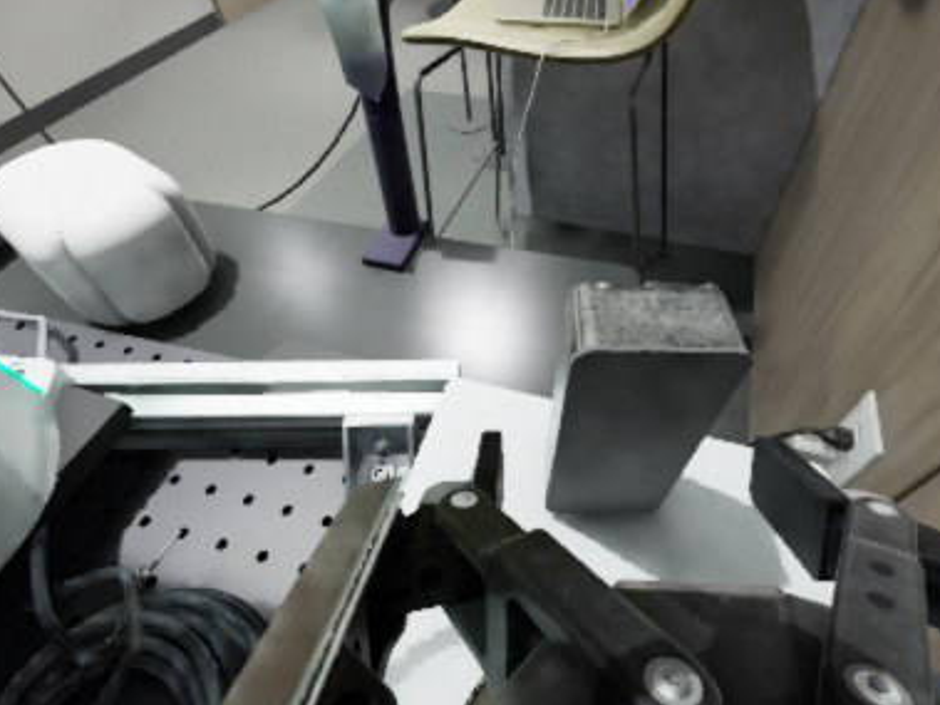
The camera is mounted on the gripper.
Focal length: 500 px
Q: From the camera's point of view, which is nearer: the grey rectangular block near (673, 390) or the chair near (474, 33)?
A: The grey rectangular block
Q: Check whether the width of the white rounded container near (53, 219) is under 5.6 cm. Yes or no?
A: No
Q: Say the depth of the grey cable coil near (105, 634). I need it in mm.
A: 241 mm
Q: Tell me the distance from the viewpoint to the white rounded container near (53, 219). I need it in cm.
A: 33 cm
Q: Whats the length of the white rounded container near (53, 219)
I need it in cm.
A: 16 cm
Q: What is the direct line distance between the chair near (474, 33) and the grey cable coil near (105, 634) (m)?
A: 0.80 m
